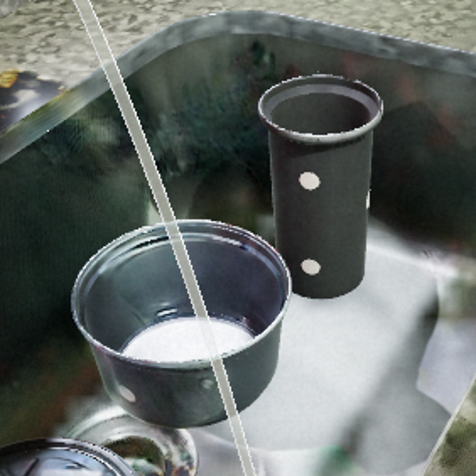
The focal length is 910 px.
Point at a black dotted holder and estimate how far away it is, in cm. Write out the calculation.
Position in the image: (329, 169)
Edge pixels: (320, 76), (320, 298)
Span in pixels = 298 − 76 = 222 px
Physical span ≈ 15.7 cm
Distance from the camera = focal length × physical span / span in pixels = 910 × 15.7 / 222 = 64.4 cm
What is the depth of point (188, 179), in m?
0.723
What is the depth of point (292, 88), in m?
0.629
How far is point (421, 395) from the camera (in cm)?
58.7
